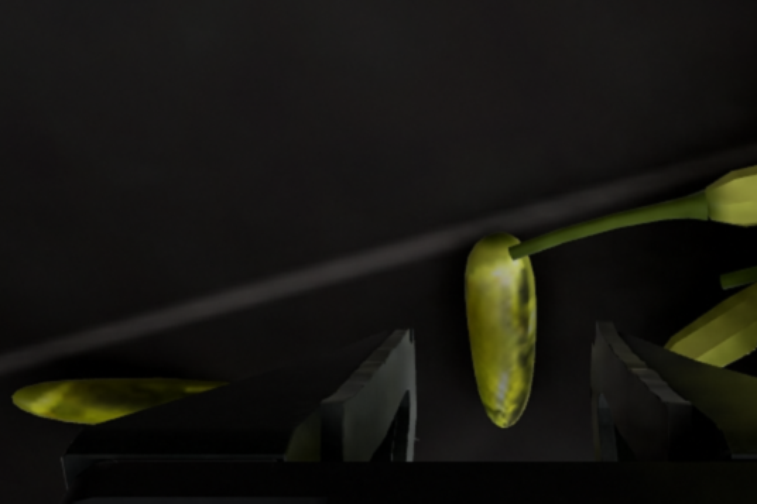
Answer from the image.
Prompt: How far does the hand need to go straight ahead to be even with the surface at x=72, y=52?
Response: 0.01m

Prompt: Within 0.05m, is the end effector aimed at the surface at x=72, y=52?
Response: no

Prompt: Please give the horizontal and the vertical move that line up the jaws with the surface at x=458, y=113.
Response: 0.01m to the left and 0.04m up

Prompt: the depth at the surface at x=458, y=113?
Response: 0.17m

